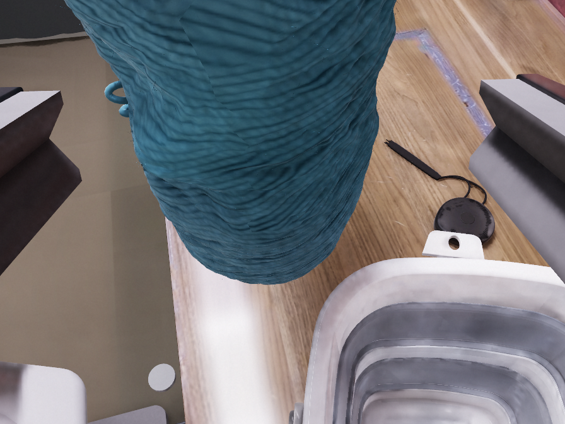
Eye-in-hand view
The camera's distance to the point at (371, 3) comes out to fourteen centimetres.
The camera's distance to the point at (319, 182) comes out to twenty centimetres.
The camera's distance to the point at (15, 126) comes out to eight centimetres.
